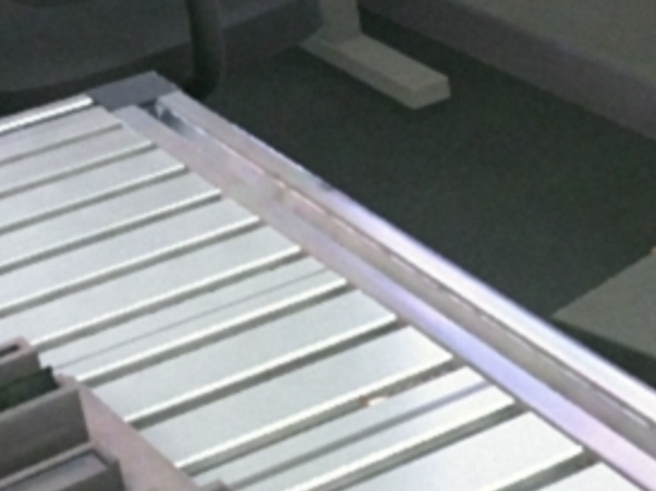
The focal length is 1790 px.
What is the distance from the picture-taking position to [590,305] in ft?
5.519

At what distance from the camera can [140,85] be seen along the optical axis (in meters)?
0.947

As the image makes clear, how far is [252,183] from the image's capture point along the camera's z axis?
0.836 meters

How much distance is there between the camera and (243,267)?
2.390ft

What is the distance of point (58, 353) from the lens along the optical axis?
68.3cm

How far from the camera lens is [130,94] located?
93.5 cm

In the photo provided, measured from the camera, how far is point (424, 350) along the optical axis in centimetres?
64.3

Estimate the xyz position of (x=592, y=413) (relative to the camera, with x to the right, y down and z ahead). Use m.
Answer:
(0.090, 0.057, 0.610)

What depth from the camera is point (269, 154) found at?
83.4 cm

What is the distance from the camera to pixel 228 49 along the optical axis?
6.694ft
